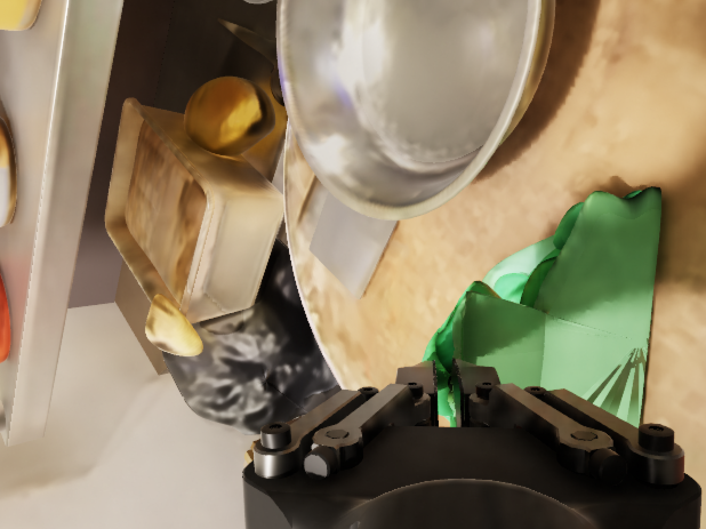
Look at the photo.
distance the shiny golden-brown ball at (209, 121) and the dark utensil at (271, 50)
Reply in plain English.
I'd say 9.2 cm.

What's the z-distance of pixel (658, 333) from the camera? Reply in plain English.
About 28.5 cm from the camera.

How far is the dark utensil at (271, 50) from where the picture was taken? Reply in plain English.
Depth: 56.7 cm.

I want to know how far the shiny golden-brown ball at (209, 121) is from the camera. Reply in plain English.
Somewhere near 56.4 cm.

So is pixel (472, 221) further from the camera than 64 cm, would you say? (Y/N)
N

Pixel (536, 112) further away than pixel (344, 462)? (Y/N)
Y

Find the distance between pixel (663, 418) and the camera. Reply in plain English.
28.7 cm.

